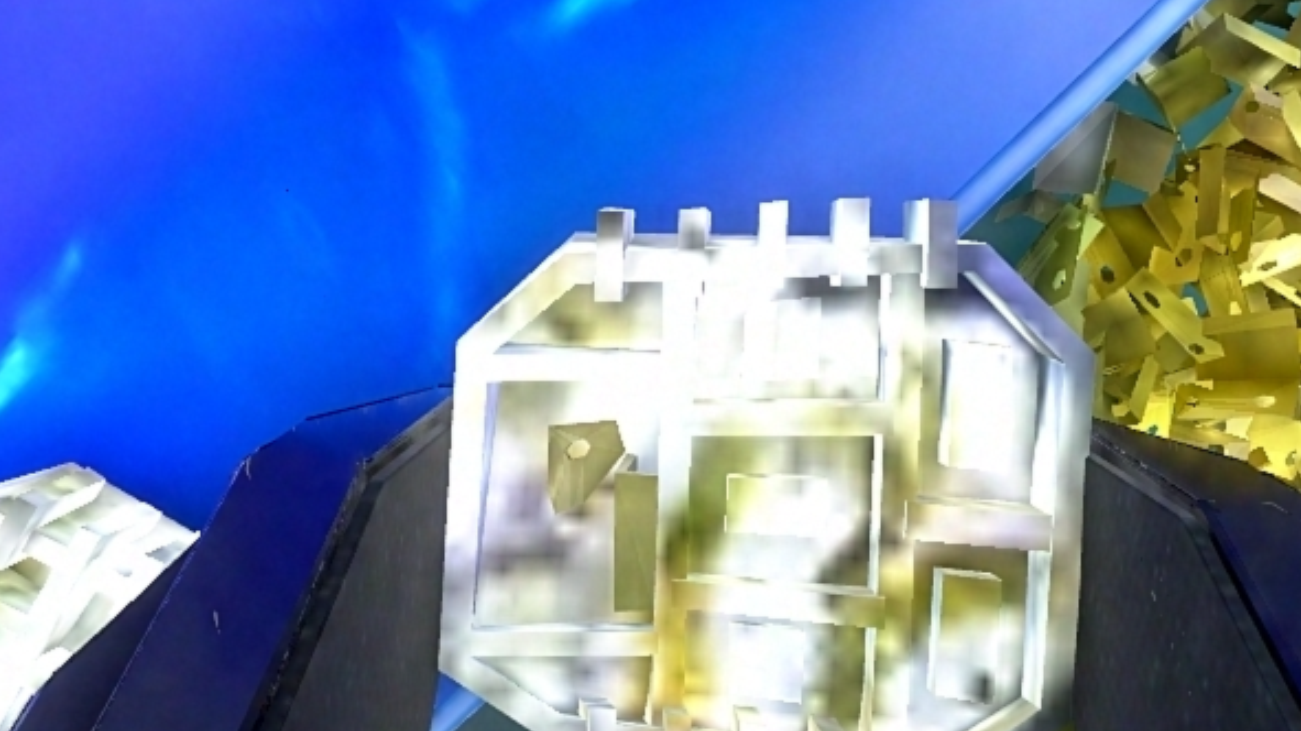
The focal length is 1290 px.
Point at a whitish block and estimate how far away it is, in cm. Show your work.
Location: (899, 573)
Edges: (449, 482), (1083, 527)
Size in the image = sqrt((1083 - 449)**2 + (527 - 482)**2) = 636 px
True size ~ 4.5 cm
Distance = focal length * true size / size in the image = 1290 * 4.5 / 636 = 9.1 cm
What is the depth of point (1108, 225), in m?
0.151
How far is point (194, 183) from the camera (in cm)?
12.3
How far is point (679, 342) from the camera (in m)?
0.093
